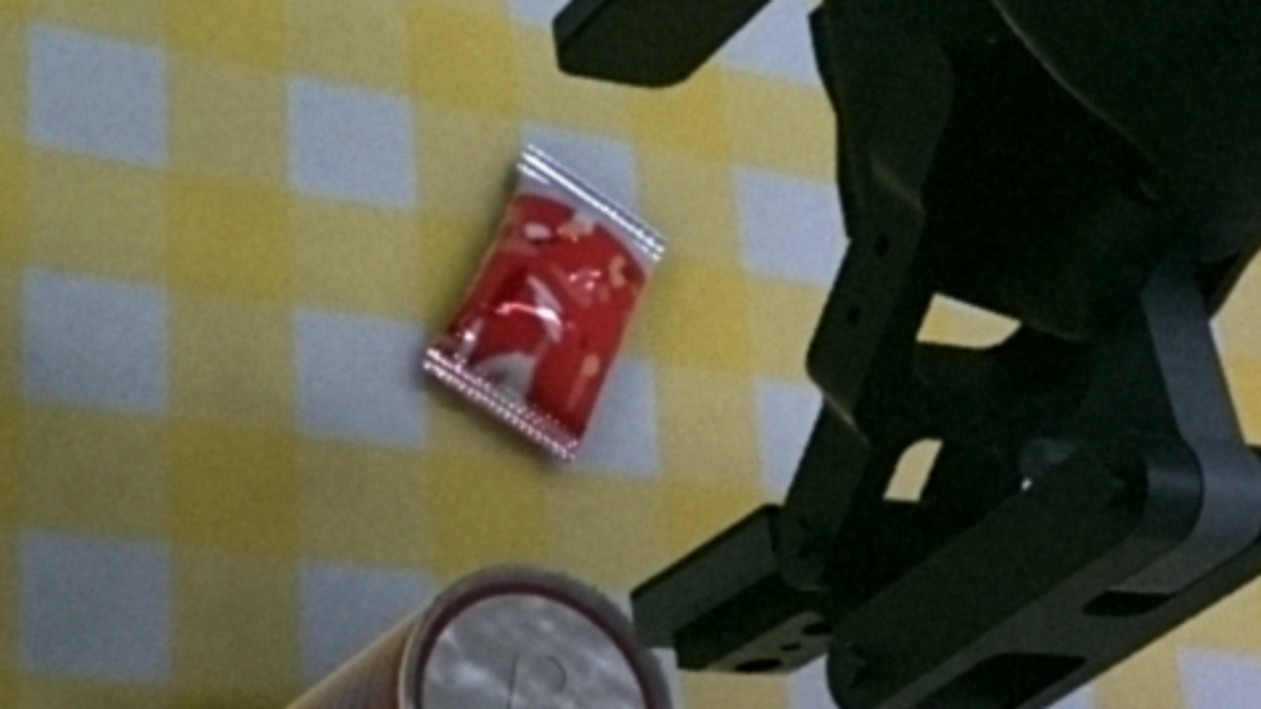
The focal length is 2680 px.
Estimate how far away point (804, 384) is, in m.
0.60
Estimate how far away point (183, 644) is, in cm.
50.0
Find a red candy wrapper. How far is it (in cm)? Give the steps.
Pixel: (537, 287)
Edge pixels: (479, 271), (620, 339)
Size in the image = √((620 - 479)² + (339 - 271)²) = 157 px
True size ≈ 3.3 cm
Distance = focal length × true size / size in the image = 2680 × 3.3 / 157 = 56.3 cm
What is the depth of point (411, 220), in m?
0.57
